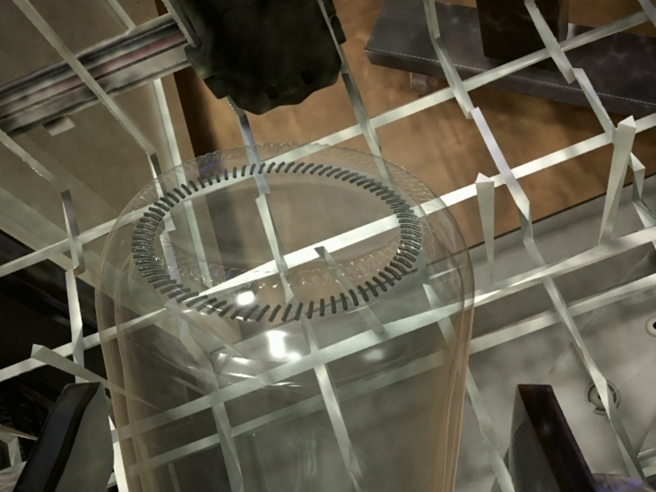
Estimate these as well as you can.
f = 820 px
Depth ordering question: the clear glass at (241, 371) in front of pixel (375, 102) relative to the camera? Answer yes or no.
Yes

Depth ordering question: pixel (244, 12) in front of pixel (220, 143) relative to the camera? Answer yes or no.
Yes

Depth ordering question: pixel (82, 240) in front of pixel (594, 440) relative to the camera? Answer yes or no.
No

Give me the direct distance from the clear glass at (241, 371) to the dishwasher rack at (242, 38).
19.6 centimeters or so.

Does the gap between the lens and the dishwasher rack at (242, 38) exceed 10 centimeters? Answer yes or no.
Yes

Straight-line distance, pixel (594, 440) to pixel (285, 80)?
~18.1 centimeters

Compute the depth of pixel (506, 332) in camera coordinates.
The depth is 29.2 centimeters.

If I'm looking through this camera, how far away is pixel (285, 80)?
33.1 centimeters, roughly.

